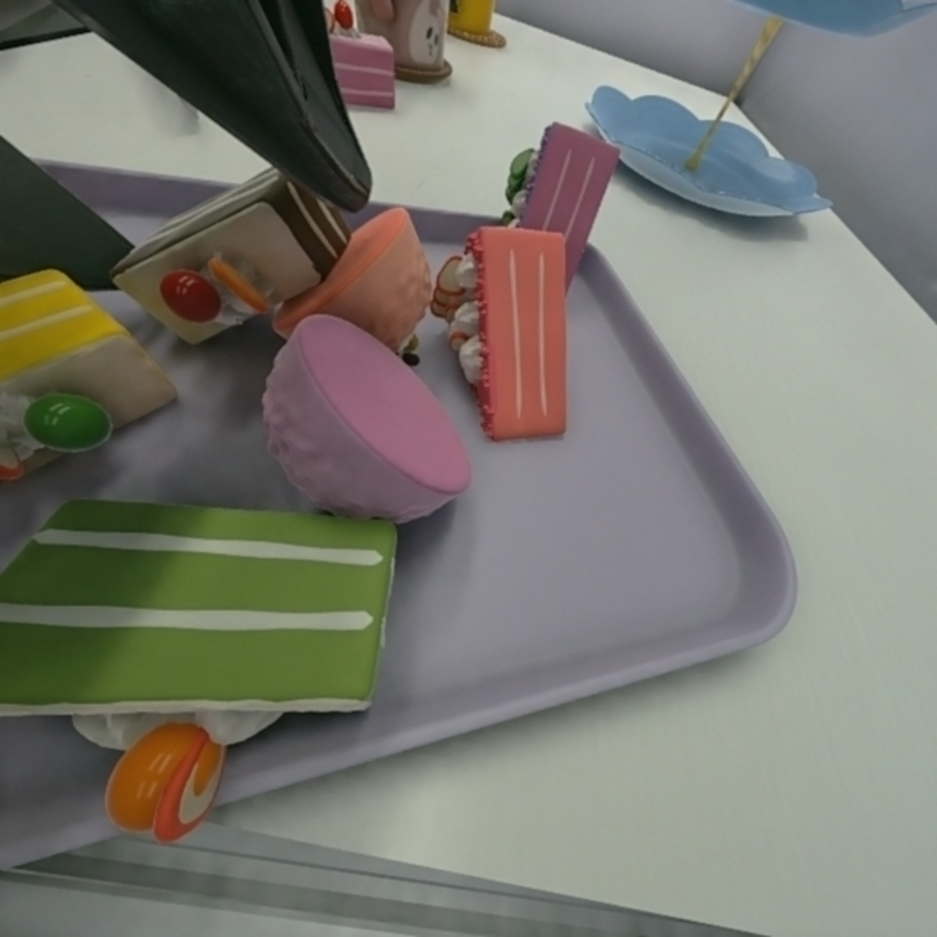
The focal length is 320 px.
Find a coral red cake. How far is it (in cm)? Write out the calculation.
Position in the image: (502, 334)
Opposite edges: (497, 227), (497, 443)
Apparent size = 443 - 227 = 216 px
Physical size: about 7.3 cm
Depth = focal length * physical size / apparent size = 320 * 7.3 / 216 = 10.8 cm
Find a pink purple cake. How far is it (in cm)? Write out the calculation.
Position in the image: (406, 464)
Opposite edges: (278, 353), (434, 509)
Apparent size = sqrt((434 - 278)^2 + (509 - 353)^2) = 221 px
Physical size: about 4.7 cm
Depth = focal length * physical size / apparent size = 320 * 4.7 / 221 = 6.8 cm
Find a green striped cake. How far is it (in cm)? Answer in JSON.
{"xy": [158, 630], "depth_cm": 5.4}
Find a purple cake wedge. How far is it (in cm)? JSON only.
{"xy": [584, 169], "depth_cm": 14.5}
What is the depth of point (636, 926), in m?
0.107
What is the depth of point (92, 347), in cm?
8.3
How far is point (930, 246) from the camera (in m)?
0.314
